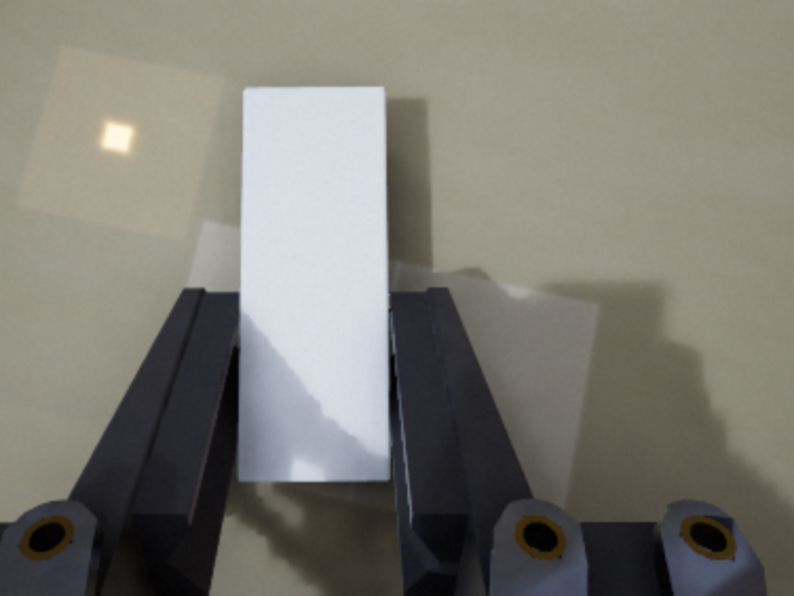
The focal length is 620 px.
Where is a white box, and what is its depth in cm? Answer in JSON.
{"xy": [309, 277], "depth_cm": 12.4}
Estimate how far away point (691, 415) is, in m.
0.149
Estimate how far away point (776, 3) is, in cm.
16.1
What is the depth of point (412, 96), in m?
0.159
